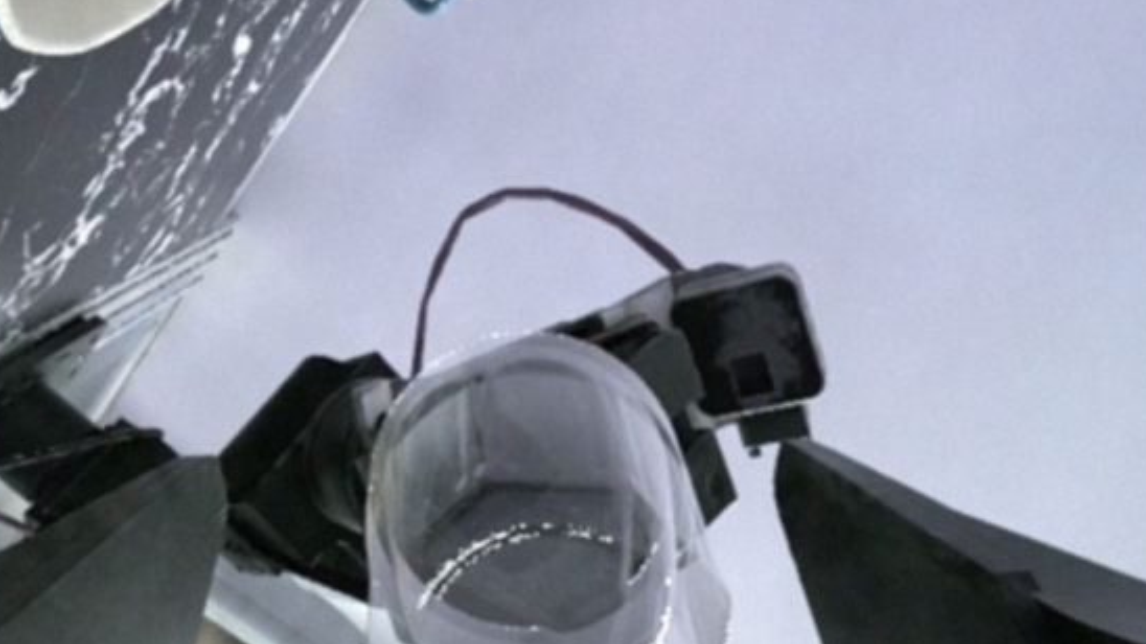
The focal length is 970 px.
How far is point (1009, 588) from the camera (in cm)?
8.4
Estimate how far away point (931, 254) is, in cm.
79.7
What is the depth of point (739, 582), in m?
0.915
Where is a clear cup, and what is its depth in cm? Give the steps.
Pixel: (551, 640)
Edges: (370, 575), (725, 582)
Size in pixels = √((725 - 370)² + (582 - 575)²) = 355 px
Actual size ≈ 4.4 cm
Distance = focal length · actual size / size in pixels = 970 · 4.4 / 355 = 12.0 cm
